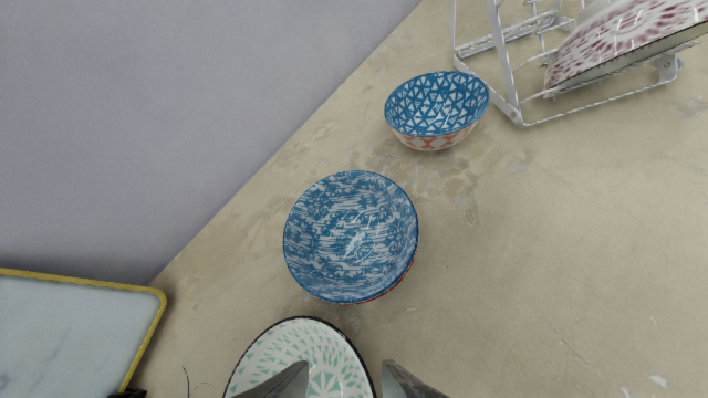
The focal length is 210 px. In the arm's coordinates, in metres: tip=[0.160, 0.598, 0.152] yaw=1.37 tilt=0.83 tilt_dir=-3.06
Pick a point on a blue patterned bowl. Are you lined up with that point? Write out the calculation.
Blue patterned bowl: at (358, 259)
Spot straight below the gripper: (386, 339)
Gap right in the picture ≈ -0.019 m
Gap up in the picture ≈ 0.068 m
Picture right, in the arm's axes = (cos(yaw), sin(yaw)) = (cos(1.37), sin(1.37)) = (0.199, 0.980)
Picture up, in the arm's axes = (-sin(yaw), cos(yaw)) = (-0.980, 0.199)
Move = gap right · picture right + gap up · picture up = -0.019 · (0.199, 0.980) + 0.068 · (-0.980, 0.199) = (-0.070, -0.005) m
Goal = tip + move = (0.160, 0.598) + (-0.070, -0.005) = (0.090, 0.593) m
Length of the move = √((-0.070)² + (-0.005)²) = 0.070 m
Lined up (within 0.02 m)? 0.070 ≥ 0.02, so no
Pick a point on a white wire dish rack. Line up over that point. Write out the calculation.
White wire dish rack: at (670, 72)
Spot straight below the gripper: (386, 339)
Gap right in the picture ≈ 0.332 m
Gap up in the picture ≈ 0.244 m
Picture right, in the arm's axes = (cos(yaw), sin(yaw)) = (cos(1.37), sin(1.37)) = (0.199, 0.980)
Picture up, in the arm's axes = (-sin(yaw), cos(yaw)) = (-0.980, 0.199)
Move = gap right · picture right + gap up · picture up = 0.332 · (0.199, 0.980) + 0.244 · (-0.980, 0.199) = (-0.173, 0.374) m
Goal = tip + move = (0.160, 0.598) + (-0.173, 0.374) = (-0.013, 0.972) m
Length of the move = √((-0.173)² + 0.374²) = 0.412 m
Already lined up (within 0.02 m)? 0.412 ≥ 0.02, so no
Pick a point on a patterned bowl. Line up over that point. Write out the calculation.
Patterned bowl: at (450, 105)
Spot straight below the gripper: (386, 339)
Gap right in the picture ≈ 0.114 m
Gap up in the picture ≈ 0.267 m
Picture right, in the arm's axes = (cos(yaw), sin(yaw)) = (cos(1.37), sin(1.37)) = (0.199, 0.980)
Picture up, in the arm's axes = (-sin(yaw), cos(yaw)) = (-0.980, 0.199)
Move = gap right · picture right + gap up · picture up = 0.114 · (0.199, 0.980) + 0.267 · (-0.980, 0.199) = (-0.239, 0.165) m
Goal = tip + move = (0.160, 0.598) + (-0.239, 0.165) = (-0.079, 0.763) m
Length of the move = √((-0.239)² + 0.165²) = 0.290 m
Already lined up (within 0.02 m)? 0.290 ≥ 0.02, so no
